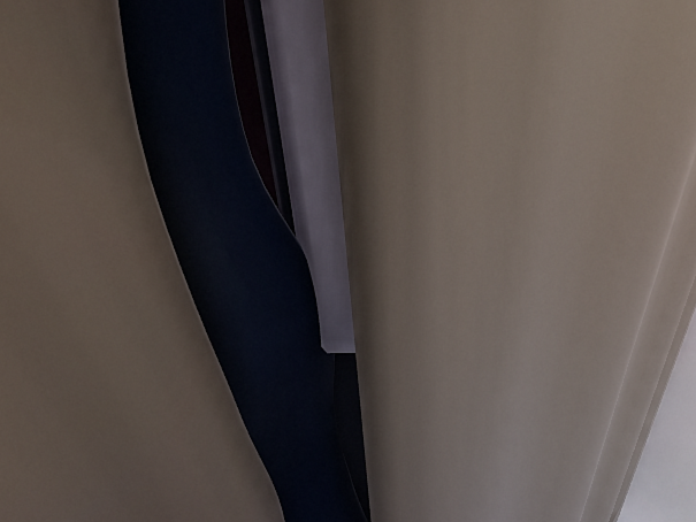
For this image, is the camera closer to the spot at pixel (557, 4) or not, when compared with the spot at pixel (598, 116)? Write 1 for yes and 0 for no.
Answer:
1
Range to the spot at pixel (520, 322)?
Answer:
68 millimeters
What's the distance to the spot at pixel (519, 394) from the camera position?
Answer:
81 millimeters
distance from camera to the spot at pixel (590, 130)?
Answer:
66 millimeters
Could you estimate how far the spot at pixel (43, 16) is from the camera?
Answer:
29 millimeters
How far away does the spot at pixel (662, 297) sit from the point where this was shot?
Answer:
151 millimeters
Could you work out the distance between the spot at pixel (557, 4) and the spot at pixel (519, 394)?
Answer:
103 millimeters
